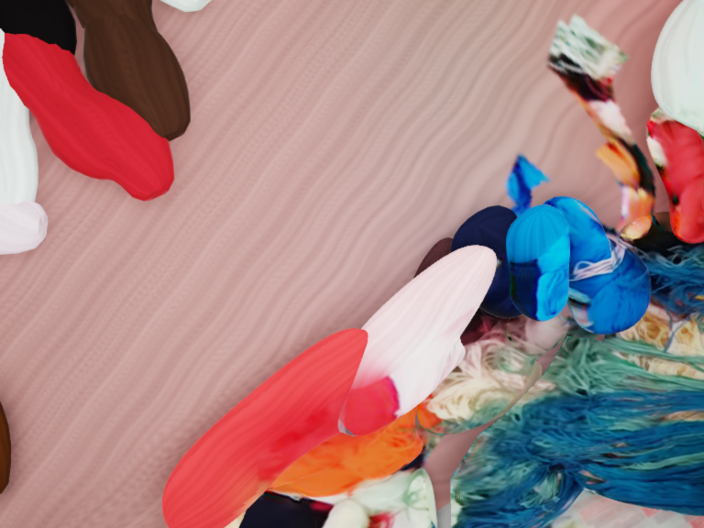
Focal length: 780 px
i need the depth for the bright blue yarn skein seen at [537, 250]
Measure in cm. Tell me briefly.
Close to 74.2 cm.
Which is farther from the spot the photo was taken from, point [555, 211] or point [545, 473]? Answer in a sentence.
Point [545, 473] is the more distant one.
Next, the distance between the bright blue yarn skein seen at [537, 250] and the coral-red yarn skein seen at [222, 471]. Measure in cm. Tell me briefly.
Roughly 36.6 cm in a straight line.
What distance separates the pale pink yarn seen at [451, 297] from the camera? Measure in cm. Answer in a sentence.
The camera is 72.7 cm from the pale pink yarn seen at [451, 297].
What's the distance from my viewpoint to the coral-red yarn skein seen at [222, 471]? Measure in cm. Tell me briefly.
About 74.8 cm from the camera.
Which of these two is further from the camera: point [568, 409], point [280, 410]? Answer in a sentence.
Point [568, 409] is more distant.
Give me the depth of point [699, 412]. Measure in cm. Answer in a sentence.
Its depth is about 90.5 cm.
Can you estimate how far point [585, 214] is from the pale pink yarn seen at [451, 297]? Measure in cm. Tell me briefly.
roughly 15.6 cm
